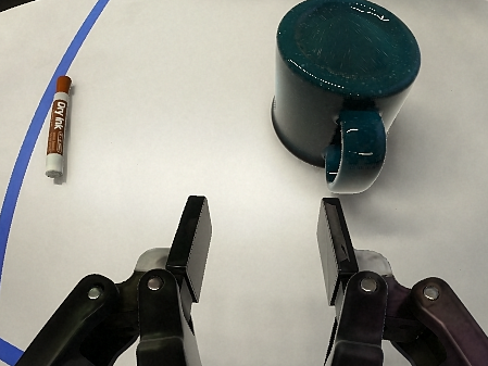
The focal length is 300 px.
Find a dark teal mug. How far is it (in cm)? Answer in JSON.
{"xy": [334, 71], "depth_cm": 16.3}
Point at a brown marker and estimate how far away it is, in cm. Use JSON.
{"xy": [51, 149], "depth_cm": 22.6}
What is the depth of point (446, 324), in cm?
6.0
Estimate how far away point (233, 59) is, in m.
0.288
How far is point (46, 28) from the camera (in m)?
0.340
